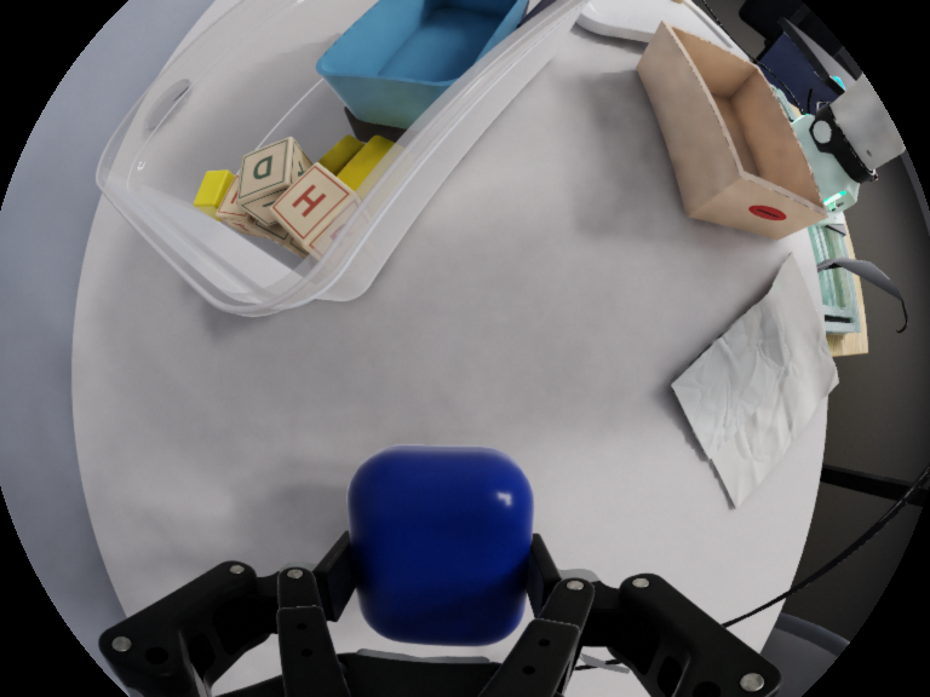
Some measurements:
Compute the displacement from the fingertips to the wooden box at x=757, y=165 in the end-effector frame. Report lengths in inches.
right: 10.8 in / up: 10.1 in / forward: 1.6 in
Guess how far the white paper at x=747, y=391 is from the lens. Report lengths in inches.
6.9 in
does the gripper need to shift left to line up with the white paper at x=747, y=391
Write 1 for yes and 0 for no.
0
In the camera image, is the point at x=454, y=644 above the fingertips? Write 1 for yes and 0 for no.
0
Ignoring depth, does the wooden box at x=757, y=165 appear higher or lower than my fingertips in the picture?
higher
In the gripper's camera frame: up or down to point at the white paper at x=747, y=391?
up
